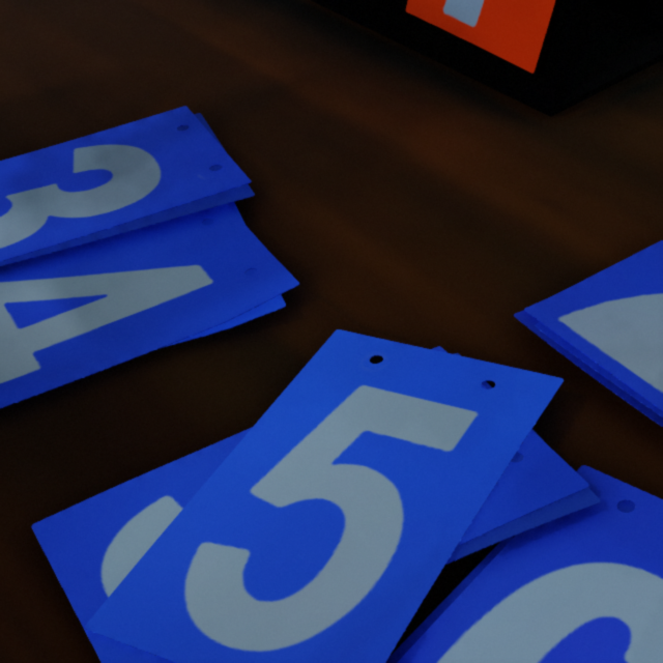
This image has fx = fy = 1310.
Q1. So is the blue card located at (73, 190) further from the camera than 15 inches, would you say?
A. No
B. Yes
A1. B

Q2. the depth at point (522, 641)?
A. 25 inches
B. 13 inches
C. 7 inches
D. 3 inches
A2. B

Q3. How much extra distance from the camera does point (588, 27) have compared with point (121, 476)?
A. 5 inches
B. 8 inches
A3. B

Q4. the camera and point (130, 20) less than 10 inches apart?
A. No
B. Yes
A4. A

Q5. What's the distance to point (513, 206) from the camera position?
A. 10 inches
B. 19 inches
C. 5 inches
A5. B

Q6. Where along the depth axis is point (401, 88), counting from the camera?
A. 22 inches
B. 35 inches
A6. A

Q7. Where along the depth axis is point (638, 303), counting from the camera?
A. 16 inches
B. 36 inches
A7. A

